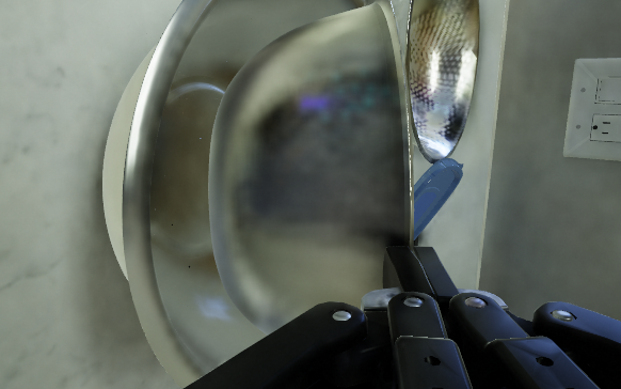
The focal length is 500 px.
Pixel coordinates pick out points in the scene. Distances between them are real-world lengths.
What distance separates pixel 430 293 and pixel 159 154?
0.244m

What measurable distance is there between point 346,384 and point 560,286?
0.666 m

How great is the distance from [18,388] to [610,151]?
66.7 cm

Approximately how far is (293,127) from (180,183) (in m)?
0.188

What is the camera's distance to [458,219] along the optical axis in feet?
2.377

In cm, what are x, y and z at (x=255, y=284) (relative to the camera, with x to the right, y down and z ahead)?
(-2.2, 3.6, 19.8)

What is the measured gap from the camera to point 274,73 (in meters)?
0.198

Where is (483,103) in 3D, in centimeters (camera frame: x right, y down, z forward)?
(23.8, -12.6, 68.9)

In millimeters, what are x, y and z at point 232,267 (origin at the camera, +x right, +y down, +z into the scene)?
(-32, 30, 204)

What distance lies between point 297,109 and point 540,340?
115 mm

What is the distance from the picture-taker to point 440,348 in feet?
0.314

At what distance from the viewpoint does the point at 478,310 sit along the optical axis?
11.9 centimetres

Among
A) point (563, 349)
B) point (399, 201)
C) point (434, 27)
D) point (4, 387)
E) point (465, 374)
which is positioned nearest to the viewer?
point (465, 374)

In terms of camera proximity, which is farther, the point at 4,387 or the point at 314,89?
the point at 4,387

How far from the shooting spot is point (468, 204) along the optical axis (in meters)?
0.714

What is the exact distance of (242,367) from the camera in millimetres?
98

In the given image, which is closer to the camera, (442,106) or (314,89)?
(314,89)

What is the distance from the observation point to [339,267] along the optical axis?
0.178 metres

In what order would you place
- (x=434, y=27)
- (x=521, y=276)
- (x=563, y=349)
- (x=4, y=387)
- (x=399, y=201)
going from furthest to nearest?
(x=521, y=276), (x=434, y=27), (x=4, y=387), (x=399, y=201), (x=563, y=349)

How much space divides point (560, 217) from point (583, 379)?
656mm

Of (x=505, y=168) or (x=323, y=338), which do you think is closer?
(x=323, y=338)

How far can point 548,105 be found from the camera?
669 mm

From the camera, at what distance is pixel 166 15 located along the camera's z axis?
326 millimetres
